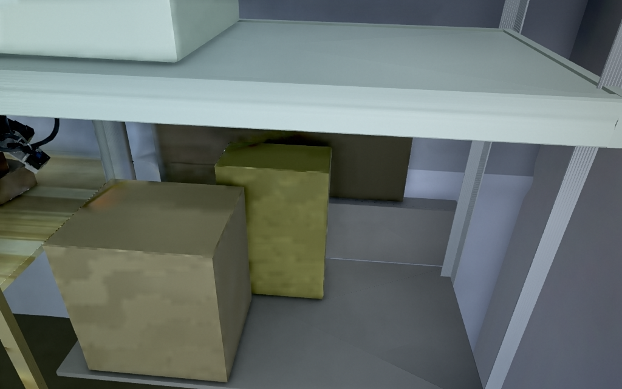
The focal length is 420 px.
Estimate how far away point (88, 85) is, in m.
0.500
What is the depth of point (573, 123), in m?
0.476
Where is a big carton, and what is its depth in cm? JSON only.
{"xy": [167, 306], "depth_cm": 77.7}
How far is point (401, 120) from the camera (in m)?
0.489
